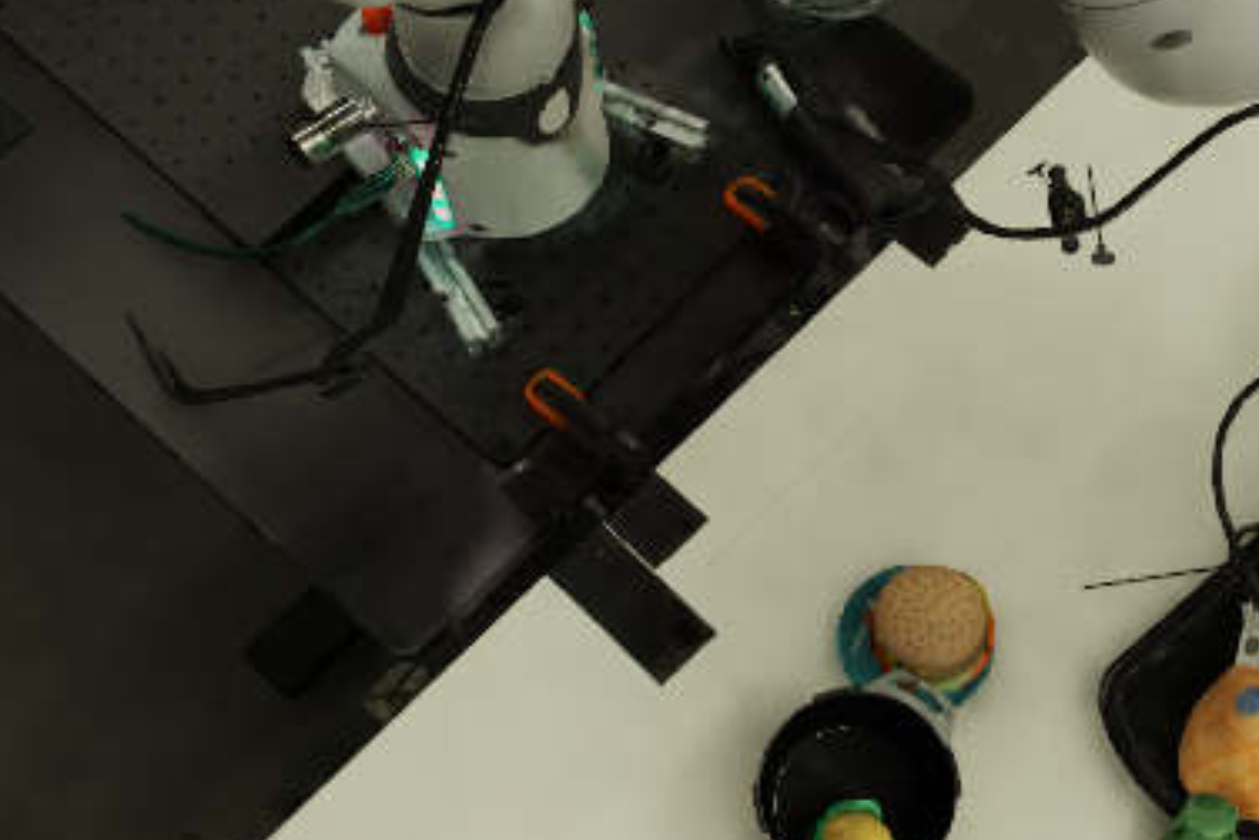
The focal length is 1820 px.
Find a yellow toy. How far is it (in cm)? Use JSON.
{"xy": [852, 834], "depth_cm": 103.1}
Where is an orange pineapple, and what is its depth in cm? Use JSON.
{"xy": [1243, 761], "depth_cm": 104.5}
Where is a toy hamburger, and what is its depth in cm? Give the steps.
Location: (912, 630)
Edge pixels: (867, 602), (993, 647)
Apparent size = √((993 − 867)² + (647 − 602)²) = 134 px
True size ≈ 8.3 cm
Distance = focal length × true size / apparent size = 1820 × 8.3 / 134 = 112.7 cm
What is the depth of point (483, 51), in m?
1.07
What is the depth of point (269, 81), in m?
1.34
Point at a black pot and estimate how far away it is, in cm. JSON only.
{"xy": [915, 761], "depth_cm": 111.0}
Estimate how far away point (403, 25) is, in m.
1.08
